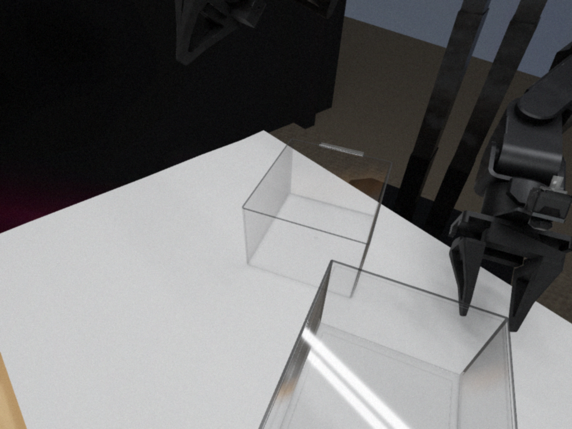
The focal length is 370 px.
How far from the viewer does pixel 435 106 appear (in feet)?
2.726

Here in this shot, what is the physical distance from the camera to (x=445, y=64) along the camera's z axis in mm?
772

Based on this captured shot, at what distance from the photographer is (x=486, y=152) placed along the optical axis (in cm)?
42.6

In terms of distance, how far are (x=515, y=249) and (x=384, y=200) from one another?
99.2cm

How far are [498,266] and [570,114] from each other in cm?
82.9

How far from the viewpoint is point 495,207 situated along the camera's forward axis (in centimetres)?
38.8

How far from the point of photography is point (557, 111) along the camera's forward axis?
40.3 centimetres

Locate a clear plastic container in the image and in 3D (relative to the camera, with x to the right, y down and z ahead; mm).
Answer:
[328,183], at (63, -46, 546)

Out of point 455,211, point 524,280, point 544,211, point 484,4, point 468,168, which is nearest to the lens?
point 544,211

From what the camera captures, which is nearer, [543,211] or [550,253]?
[543,211]

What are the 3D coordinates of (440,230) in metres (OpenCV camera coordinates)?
(0.423, 0.045, 1.005)

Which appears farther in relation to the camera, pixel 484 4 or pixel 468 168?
pixel 468 168

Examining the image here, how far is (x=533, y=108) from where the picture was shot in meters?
0.408

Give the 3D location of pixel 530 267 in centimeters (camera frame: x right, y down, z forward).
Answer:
(24.8, 5.3, 37.2)

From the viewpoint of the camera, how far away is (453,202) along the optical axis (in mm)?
937

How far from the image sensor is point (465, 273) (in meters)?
0.375

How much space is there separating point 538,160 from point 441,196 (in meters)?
0.575

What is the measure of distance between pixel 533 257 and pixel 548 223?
71 millimetres
